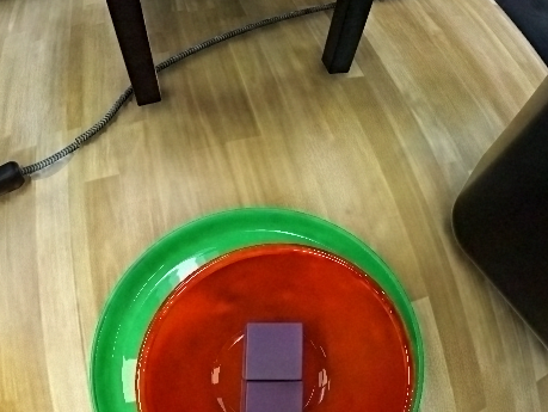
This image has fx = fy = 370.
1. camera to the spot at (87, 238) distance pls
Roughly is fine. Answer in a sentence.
From where the picture was taken, the spot at (87, 238) is about 0.23 m away.
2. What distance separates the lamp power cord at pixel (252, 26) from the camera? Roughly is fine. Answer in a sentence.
The depth of the lamp power cord at pixel (252, 26) is 0.31 m.
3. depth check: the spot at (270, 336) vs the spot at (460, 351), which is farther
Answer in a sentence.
Between the spot at (460, 351) and the spot at (270, 336), the one that lies farther from the camera is the spot at (460, 351).
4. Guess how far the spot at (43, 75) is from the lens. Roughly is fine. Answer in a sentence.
The distance between the lens and the spot at (43, 75) is 0.28 m.
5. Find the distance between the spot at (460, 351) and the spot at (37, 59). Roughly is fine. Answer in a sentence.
A string stretched from the spot at (460, 351) to the spot at (37, 59) would measure 0.43 m.
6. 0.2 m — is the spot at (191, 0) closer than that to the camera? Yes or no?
No
